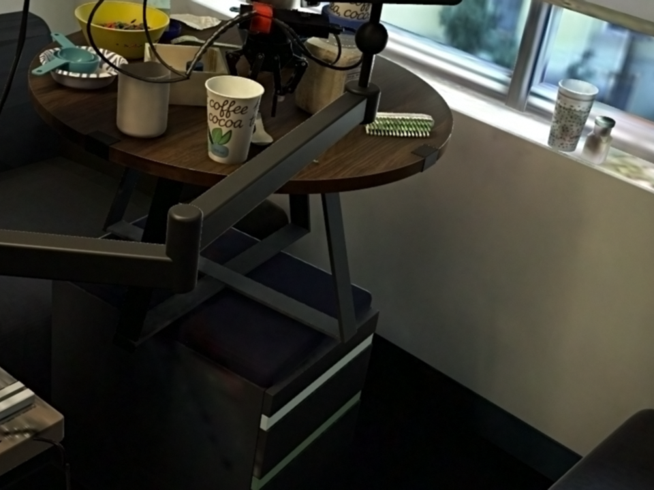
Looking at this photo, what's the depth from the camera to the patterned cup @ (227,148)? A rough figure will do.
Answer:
The depth is 1.4 m.
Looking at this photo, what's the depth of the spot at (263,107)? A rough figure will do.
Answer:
The depth is 1.7 m.
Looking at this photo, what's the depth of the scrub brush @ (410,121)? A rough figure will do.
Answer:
The depth is 1.7 m.
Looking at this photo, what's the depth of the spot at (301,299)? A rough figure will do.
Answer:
The depth is 1.9 m.
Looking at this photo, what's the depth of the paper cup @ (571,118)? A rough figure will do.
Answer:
The depth is 2.2 m.
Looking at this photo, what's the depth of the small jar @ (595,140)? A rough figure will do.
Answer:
The depth is 2.2 m.
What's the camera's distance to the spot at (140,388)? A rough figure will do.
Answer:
Somewhere near 1.9 m.
